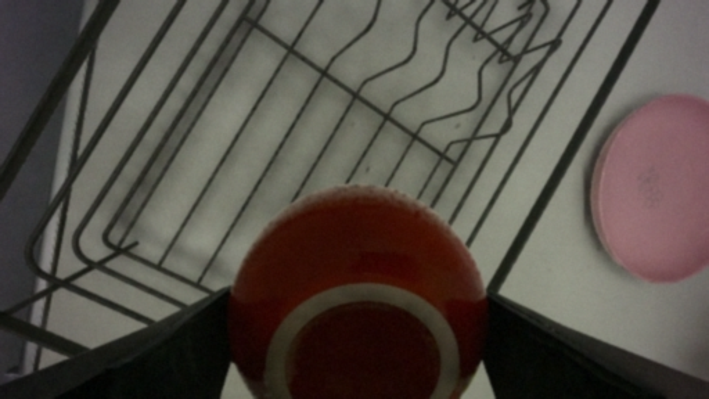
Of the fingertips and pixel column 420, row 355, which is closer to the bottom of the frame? Pixel column 420, row 355
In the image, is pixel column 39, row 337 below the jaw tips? Yes
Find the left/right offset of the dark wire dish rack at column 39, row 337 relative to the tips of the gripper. Left 14.6 cm
